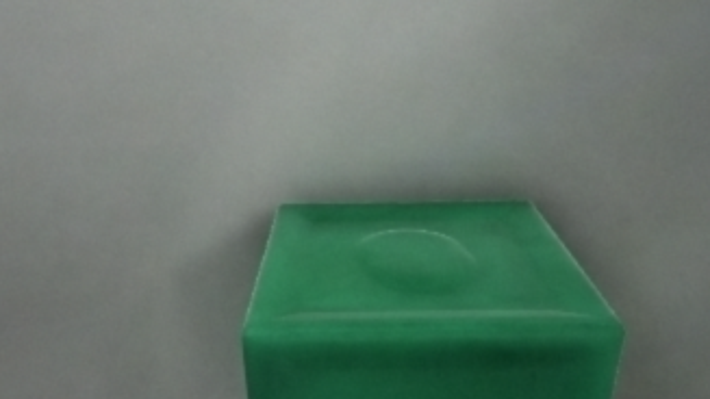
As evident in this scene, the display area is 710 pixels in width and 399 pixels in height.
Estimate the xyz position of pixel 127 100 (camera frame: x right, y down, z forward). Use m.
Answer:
(-0.046, -0.019, 0.130)

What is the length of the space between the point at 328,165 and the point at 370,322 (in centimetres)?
5.3

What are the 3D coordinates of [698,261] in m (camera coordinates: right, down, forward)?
(0.076, 0.014, 0.145)

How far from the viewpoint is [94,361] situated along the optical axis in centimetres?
15.2

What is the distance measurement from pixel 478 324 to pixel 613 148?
65mm

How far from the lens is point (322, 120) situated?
13.2 centimetres

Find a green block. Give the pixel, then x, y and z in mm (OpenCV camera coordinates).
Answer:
(454, 361), at (14, 23, 90)

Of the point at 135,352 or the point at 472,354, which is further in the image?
the point at 135,352

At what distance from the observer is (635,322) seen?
0.150 m

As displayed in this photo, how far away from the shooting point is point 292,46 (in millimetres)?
127

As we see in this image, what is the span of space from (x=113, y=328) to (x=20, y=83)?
5.8cm

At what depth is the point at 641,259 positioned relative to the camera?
0.473 feet

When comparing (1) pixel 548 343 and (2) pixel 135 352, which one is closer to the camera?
(1) pixel 548 343

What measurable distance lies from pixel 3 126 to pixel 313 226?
0.067 metres

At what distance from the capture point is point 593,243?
14.3 centimetres

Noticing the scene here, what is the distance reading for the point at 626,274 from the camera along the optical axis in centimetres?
14.5

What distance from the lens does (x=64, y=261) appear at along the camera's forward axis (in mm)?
142
